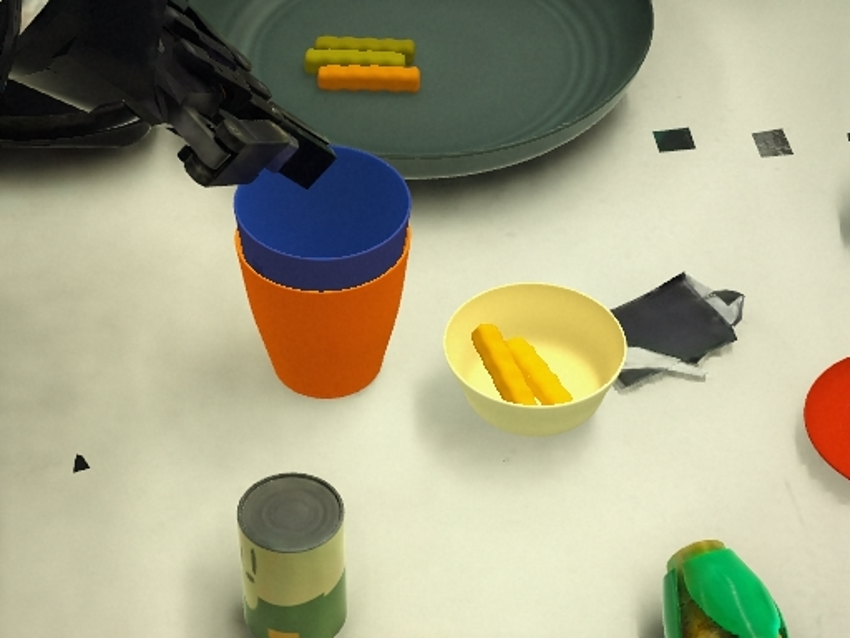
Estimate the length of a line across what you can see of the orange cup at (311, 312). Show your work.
Physical span ≈ 6.5 cm
Endpoints: (252, 313), (398, 311)
Apparent span = √((398 − 252)² + (313 − 311)²) = 146 px
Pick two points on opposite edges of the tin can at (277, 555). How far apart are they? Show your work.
Physical span ≈ 4.2 cm
Endpoints: (240, 557), (345, 553)
Apparent span = √((345 − 240)² + (557 − 553)²) = 105 px
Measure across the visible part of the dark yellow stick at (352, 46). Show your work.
Physical span ≈ 5.3 cm
Endpoints: (315, 43), (414, 52)
Apparent span = √((414 − 315)² + (52 − 43)²) = 99 px
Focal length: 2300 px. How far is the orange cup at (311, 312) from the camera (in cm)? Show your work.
Distance from the camera = focal length × physical span ÷ apparent span = 2300 × 6.5 ÷ 146 = 102.4 cm
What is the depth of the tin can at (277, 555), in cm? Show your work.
Distance from the camera = focal length × physical span ÷ apparent span = 2300 × 4.2 ÷ 105 = 92.0 cm
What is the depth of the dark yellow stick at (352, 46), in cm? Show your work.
Distance from the camera = focal length × physical span ÷ apparent span = 2300 × 5.3 ÷ 99 = 123.1 cm
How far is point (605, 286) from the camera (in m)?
1.115
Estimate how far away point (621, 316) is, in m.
1.096
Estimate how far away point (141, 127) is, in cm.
119.0
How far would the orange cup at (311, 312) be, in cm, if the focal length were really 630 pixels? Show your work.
Distance from the camera = focal length × physical span ÷ apparent span = 630 × 6.5 ÷ 146 = 28.0 cm
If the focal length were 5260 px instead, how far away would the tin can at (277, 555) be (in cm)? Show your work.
Distance from the camera = focal length × physical span ÷ apparent span = 5260 × 4.2 ÷ 105 = 210.4 cm
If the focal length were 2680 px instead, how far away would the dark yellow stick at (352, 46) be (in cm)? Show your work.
Distance from the camera = focal length × physical span ÷ apparent span = 2680 × 5.3 ÷ 99 = 143.5 cm
